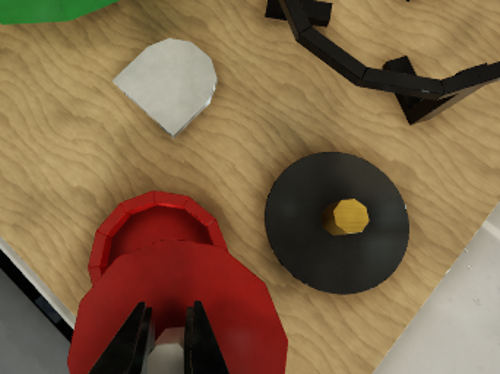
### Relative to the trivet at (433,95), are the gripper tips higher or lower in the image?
Lower.

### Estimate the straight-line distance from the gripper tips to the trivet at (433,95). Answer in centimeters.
About 12.6 cm.

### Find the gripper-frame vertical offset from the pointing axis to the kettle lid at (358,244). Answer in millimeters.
Down: 22 mm.

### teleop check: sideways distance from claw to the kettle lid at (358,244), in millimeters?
Right: 74 mm.

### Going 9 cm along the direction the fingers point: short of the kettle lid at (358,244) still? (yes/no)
No.

